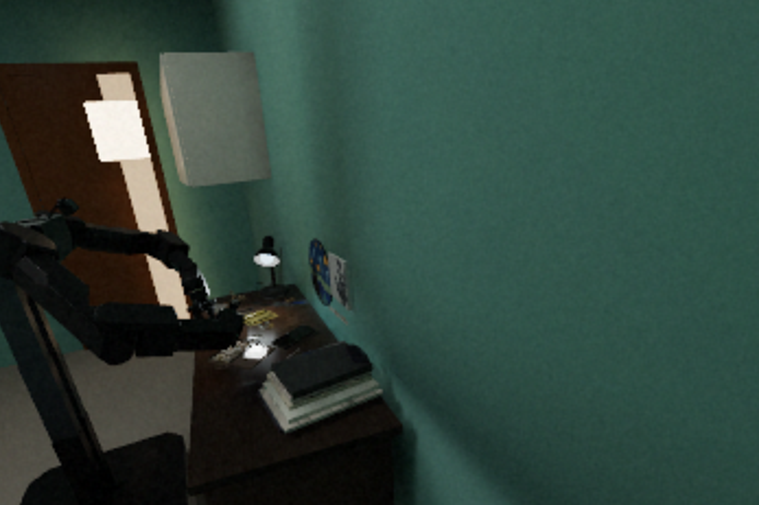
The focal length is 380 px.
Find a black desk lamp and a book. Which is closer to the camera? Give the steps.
Black desk lamp: at (261, 259), depth ≈ 169.8 cm
Book: at (316, 372), depth ≈ 97.9 cm
Comparison: 97.9 < 169.8
Closer to the camera: book
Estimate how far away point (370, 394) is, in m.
0.980
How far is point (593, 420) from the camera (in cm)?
45.4
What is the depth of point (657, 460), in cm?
39.2
